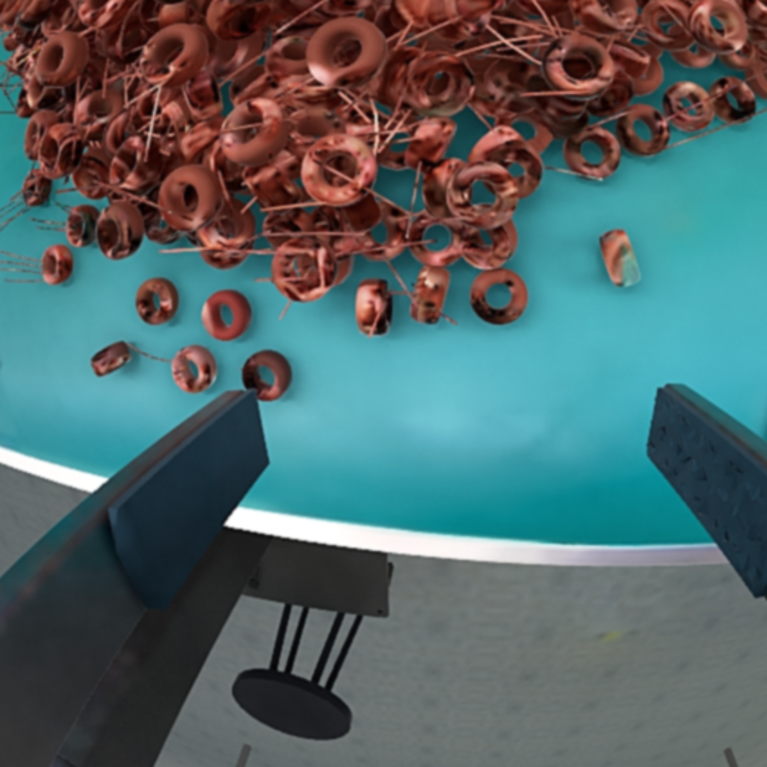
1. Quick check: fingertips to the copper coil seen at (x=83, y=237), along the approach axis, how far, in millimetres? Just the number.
107
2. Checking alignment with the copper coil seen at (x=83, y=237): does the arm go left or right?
left
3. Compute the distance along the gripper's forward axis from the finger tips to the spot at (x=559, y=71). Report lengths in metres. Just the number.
0.063
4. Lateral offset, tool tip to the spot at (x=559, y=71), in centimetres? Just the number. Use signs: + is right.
3.7
